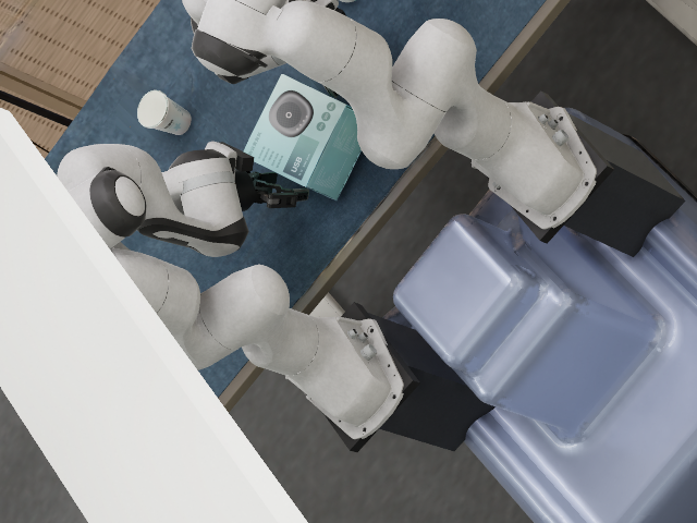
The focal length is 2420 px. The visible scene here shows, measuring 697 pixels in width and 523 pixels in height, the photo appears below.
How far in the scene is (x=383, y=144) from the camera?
3.80 metres

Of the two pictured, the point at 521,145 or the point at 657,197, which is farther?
the point at 657,197

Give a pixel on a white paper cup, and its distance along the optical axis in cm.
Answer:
(173, 116), 455.9 cm

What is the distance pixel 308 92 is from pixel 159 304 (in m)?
0.68

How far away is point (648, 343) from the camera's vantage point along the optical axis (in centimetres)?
427.2

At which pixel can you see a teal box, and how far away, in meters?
[304,122], 4.300 meters

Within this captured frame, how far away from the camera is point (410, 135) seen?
3.80 meters

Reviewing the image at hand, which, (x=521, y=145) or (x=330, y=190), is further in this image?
(x=330, y=190)

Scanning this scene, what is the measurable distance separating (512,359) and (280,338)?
0.41 m

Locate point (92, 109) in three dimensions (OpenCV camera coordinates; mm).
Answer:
(-507, -300, 4776)

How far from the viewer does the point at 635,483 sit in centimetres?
425.4

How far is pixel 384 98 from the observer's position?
3745 mm

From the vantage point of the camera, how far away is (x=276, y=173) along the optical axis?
4.38 meters

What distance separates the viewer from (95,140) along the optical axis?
4751mm

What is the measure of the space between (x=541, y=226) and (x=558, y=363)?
0.867 ft

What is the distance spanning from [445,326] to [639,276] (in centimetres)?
44.4

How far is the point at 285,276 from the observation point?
14.361ft

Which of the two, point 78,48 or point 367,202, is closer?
point 367,202

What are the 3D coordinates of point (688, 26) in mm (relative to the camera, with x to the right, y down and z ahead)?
(683, -471, 4846)
